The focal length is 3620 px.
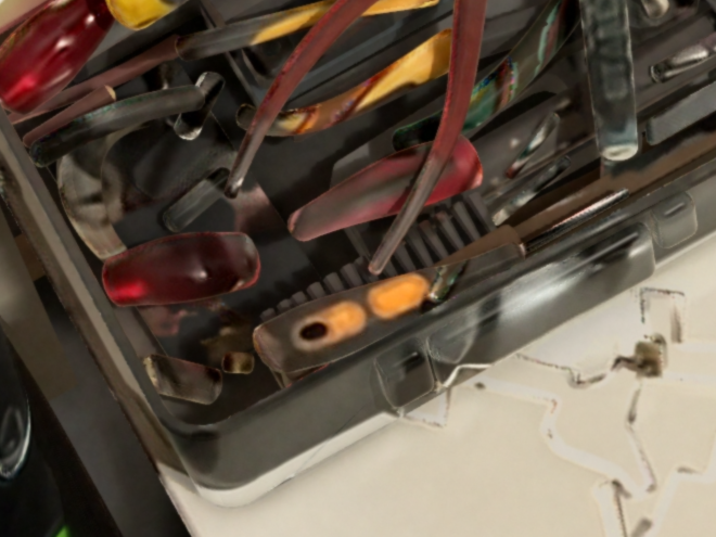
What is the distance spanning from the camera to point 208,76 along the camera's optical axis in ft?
4.79

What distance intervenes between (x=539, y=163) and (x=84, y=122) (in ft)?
0.59

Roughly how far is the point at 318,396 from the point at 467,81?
0.14 metres

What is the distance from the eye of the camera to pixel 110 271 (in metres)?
1.43

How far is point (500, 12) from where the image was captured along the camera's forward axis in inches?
57.42

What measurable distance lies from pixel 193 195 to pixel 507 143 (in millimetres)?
128

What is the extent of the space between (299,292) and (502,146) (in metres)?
0.10

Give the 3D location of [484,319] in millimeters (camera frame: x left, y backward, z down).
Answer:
(-48, -1380, 19)

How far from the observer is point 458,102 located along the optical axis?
1.39 m

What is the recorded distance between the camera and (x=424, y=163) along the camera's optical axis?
139.8cm

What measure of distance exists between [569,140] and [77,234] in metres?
0.20

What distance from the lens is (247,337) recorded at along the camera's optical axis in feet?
4.71

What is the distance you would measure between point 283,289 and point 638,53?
0.17m

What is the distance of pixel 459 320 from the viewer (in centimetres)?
138.1

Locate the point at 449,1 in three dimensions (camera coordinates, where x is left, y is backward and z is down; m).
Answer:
(-0.037, -1.461, -0.108)

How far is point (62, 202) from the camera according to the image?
1.45m

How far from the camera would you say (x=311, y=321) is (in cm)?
135.8

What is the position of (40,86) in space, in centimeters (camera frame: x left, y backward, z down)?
(12.6, -143.4, -7.2)
